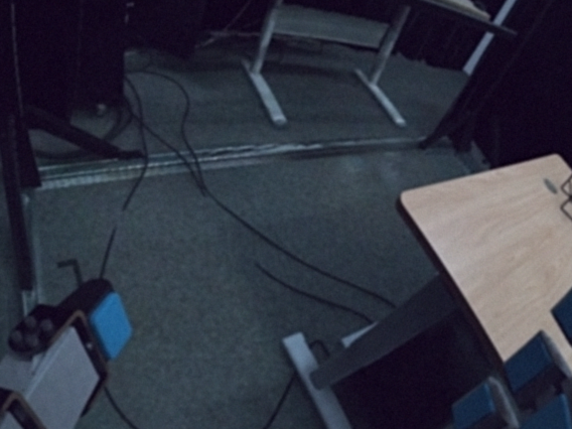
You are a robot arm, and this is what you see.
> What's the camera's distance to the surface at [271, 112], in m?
approximately 1.636 m
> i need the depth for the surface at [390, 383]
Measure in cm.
approximately 108.7 cm
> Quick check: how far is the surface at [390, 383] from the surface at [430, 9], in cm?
approximately 125.6 cm
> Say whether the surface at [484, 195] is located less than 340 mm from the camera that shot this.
no
